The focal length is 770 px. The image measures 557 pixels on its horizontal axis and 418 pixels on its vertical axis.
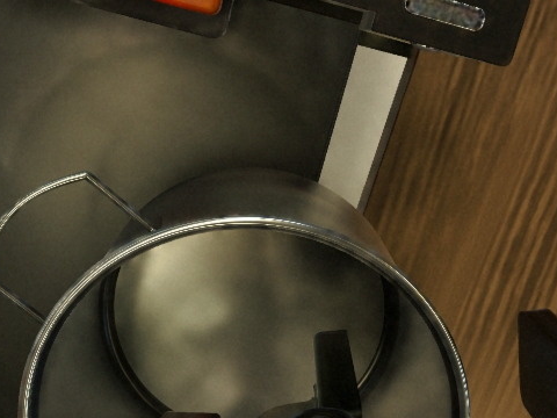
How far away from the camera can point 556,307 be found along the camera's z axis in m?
0.27

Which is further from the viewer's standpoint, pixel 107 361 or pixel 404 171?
pixel 404 171

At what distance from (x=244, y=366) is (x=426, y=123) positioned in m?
0.10

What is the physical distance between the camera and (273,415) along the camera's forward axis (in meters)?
0.14

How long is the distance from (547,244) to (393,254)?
2.06 inches

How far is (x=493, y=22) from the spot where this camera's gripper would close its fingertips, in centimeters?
7.5

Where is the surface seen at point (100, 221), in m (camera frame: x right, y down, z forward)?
(-0.052, 0.004, 0.223)

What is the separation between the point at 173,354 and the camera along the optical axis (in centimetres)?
23.2

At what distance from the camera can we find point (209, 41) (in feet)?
0.69

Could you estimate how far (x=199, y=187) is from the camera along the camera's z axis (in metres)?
0.20

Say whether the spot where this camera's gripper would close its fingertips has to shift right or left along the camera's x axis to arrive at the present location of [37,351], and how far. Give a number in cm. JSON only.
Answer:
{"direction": "left", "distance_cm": 8.2}

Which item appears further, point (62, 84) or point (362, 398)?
point (362, 398)

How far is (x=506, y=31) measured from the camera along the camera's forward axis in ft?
0.55

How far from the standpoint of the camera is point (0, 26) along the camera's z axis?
0.21 meters

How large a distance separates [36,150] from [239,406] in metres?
0.10

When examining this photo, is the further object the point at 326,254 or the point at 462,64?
the point at 462,64

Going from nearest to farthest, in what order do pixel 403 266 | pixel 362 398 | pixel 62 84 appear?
pixel 62 84, pixel 362 398, pixel 403 266

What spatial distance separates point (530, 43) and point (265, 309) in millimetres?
120

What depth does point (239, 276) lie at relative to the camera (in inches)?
8.92

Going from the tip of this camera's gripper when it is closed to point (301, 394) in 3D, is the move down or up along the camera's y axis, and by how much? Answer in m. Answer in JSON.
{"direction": "down", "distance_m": 0.024}

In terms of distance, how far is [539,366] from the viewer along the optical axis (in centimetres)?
15.3

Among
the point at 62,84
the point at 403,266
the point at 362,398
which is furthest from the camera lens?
the point at 403,266

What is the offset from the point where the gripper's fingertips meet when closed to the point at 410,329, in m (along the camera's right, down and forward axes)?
(0.003, 0.000, 0.045)

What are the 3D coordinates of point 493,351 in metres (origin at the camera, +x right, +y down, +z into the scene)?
(0.076, 0.050, 0.270)

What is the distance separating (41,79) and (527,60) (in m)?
0.15

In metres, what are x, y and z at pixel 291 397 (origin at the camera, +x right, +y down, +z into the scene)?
(0.004, 0.058, 0.237)

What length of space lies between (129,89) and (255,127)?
0.04 metres
